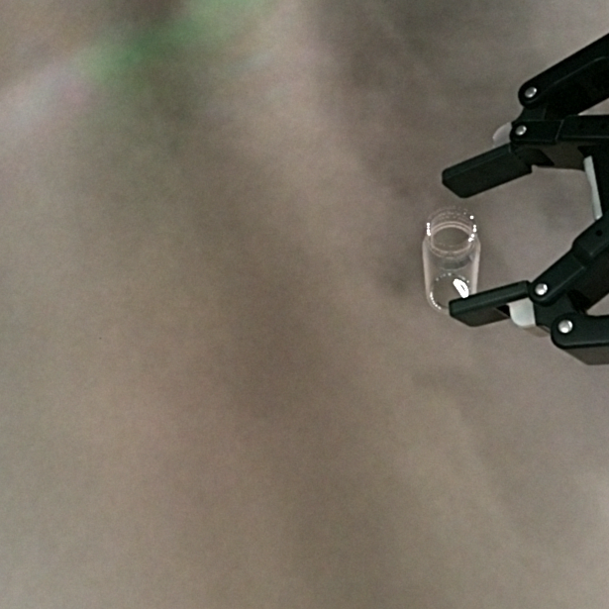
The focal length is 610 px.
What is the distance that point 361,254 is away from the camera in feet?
1.190

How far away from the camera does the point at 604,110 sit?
366 mm

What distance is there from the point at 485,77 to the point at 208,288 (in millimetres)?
227

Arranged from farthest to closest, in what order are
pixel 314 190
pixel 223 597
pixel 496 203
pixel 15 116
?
pixel 15 116, pixel 314 190, pixel 496 203, pixel 223 597

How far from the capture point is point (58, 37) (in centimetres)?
50.7

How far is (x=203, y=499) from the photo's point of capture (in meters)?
0.326

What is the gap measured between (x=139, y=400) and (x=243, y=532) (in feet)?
0.322

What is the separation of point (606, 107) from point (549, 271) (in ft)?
0.609

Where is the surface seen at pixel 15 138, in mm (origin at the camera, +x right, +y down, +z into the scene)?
(-229, -132, 468)

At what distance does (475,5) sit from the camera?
1.381ft

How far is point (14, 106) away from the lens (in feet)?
1.586

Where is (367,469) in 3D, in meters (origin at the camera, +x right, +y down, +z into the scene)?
(0.032, 0.084, 0.314)

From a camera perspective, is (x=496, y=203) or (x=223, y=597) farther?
(x=496, y=203)

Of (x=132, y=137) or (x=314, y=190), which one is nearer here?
(x=314, y=190)

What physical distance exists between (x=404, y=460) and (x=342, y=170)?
185mm

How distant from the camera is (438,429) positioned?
1.032 ft

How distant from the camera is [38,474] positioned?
1.153 feet

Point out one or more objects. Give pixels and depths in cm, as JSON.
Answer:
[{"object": "clear vial", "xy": [453, 266], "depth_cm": 28.4}]
